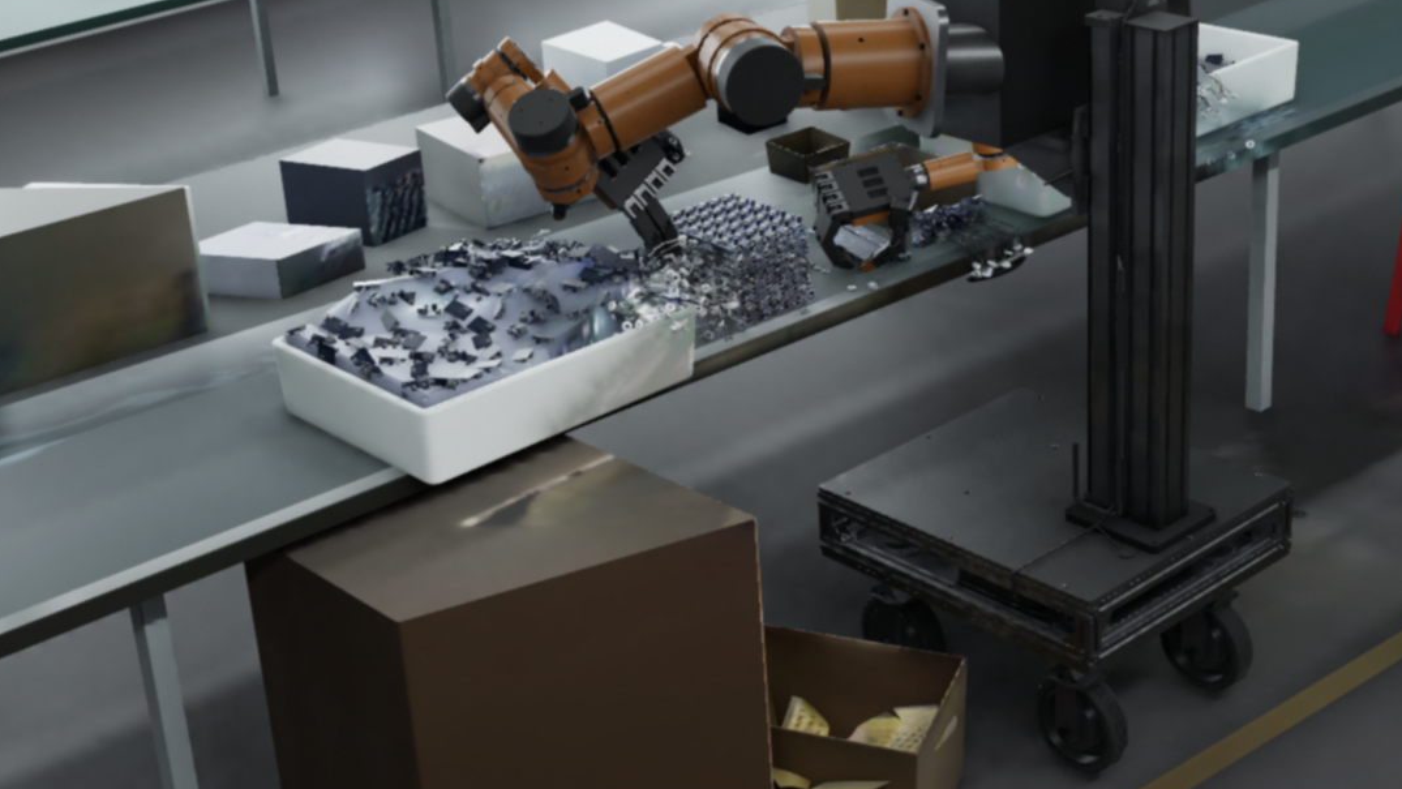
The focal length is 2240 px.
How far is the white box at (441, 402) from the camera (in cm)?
343.3
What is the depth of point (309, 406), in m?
3.41
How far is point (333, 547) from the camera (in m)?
3.24
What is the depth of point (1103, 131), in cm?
340.4
